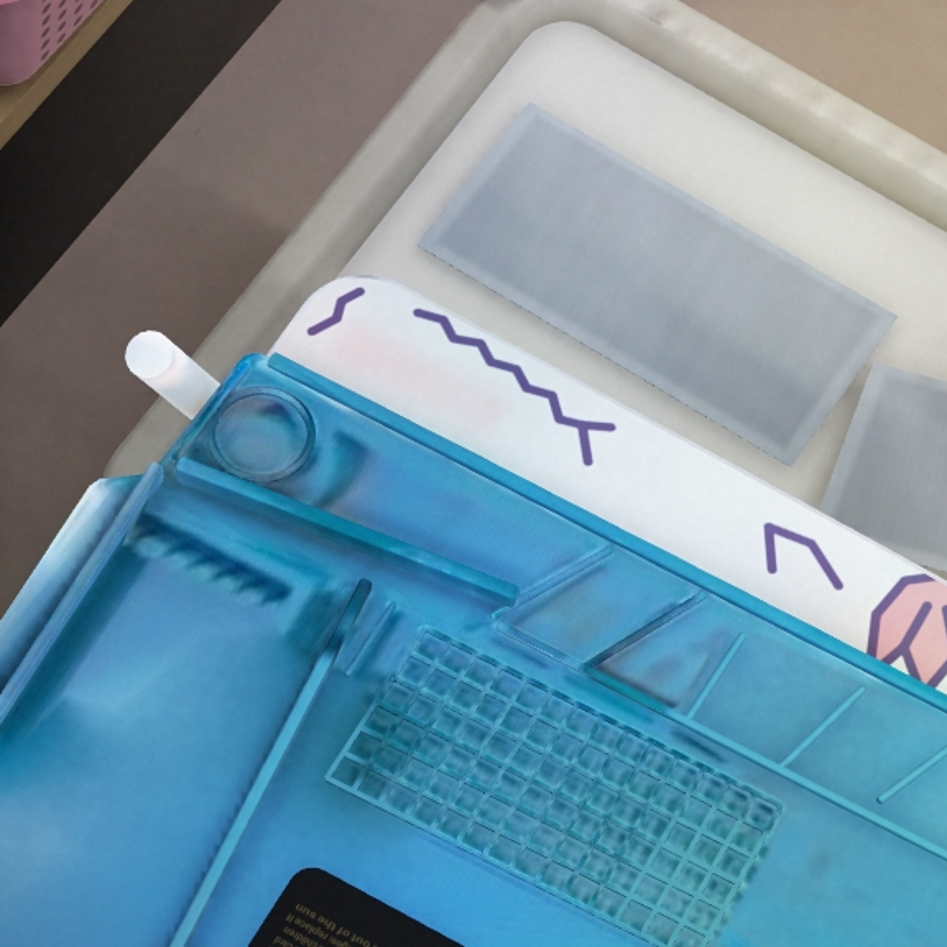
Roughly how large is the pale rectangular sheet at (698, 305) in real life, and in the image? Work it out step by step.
Real size ~ 16.6 cm
Opposite edges: (473, 171), (844, 392)
Size in the image = sqrt((844 - 473)**2 + (392 - 171)**2) = 432 px
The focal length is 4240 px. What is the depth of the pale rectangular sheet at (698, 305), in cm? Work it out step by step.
Distance = focal length * real size / size in the image = 4240 * 16.6 / 432 = 162.9 cm
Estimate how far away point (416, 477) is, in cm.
128.3
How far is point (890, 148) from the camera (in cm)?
161.5
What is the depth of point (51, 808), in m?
1.221
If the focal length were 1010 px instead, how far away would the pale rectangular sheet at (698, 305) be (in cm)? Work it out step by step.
Distance = focal length * real size / size in the image = 1010 * 16.6 / 432 = 38.8 cm
